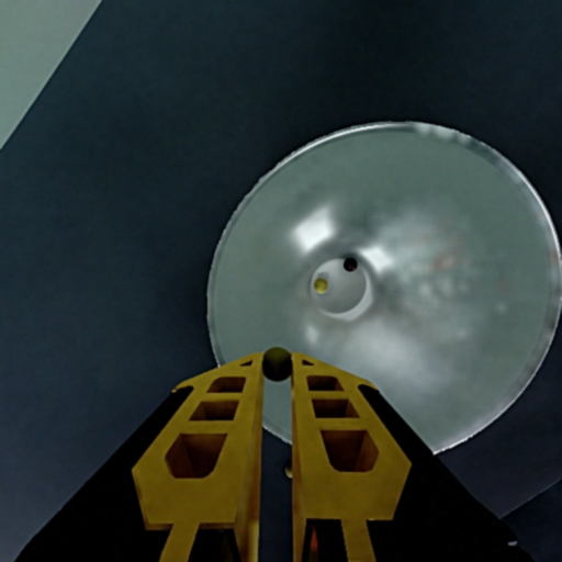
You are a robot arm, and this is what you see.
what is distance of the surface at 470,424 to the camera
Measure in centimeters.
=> The surface at 470,424 has a depth from the camera of 12.9 cm.
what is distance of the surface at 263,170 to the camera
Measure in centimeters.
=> The surface at 263,170 has a depth from the camera of 18.9 cm.
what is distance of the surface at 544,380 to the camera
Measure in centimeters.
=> The surface at 544,380 has a depth from the camera of 22.1 cm.
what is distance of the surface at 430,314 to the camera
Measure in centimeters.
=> The surface at 430,314 has a depth from the camera of 17.6 cm.
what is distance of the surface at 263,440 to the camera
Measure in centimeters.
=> The surface at 263,440 has a depth from the camera of 24.0 cm.
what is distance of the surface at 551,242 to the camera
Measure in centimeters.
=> The surface at 551,242 has a depth from the camera of 10.8 cm.
